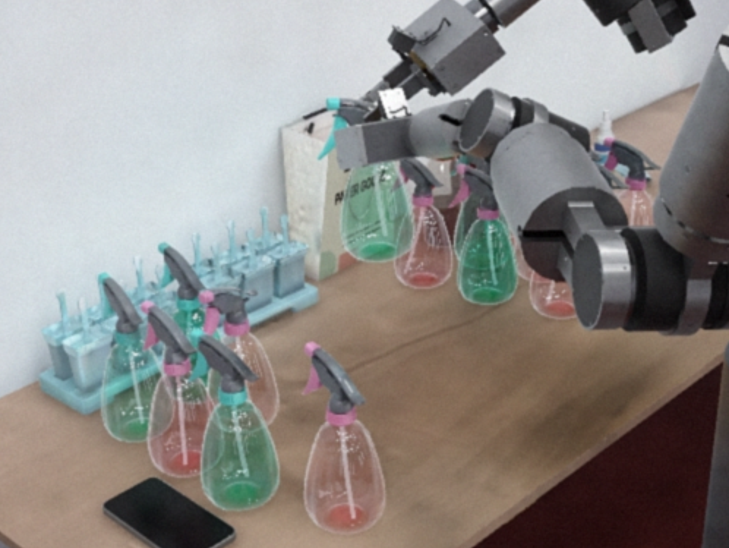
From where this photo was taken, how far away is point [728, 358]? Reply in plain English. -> 122 centimetres, roughly.
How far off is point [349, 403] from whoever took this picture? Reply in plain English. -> Approximately 122 centimetres.
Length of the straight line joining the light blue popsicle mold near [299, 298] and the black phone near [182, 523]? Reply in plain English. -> It comes to 52 centimetres.
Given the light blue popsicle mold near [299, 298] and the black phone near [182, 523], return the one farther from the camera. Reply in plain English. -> My answer is the light blue popsicle mold.
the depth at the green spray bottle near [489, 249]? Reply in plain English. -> It's 168 centimetres away.
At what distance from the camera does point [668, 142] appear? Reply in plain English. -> It's roughly 231 centimetres from the lens.
